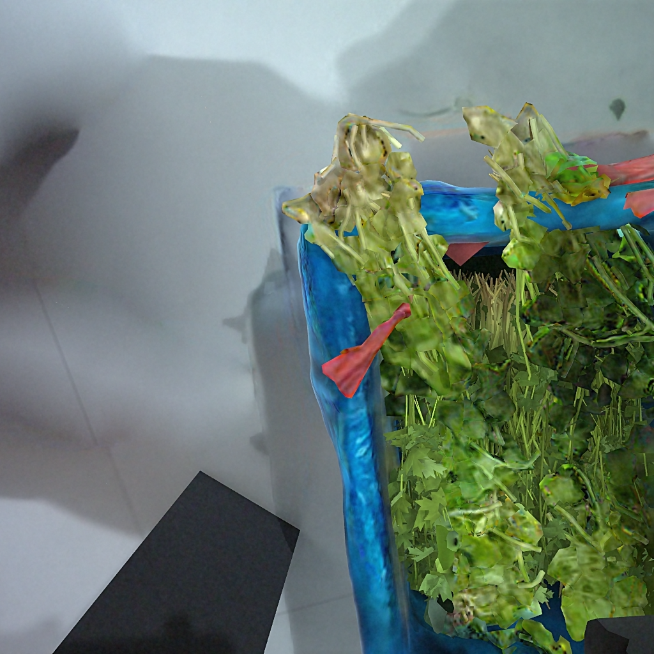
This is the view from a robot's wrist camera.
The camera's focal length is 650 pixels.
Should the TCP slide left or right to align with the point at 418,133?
Right, as far as I can tell.
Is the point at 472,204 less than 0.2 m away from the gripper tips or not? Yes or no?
no
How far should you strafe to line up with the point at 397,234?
From here, 7.4 cm right.
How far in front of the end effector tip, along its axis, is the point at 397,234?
40.5 cm in the pointing direction.
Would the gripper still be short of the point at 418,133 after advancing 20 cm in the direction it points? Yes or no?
yes
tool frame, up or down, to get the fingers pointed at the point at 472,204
Shift up.
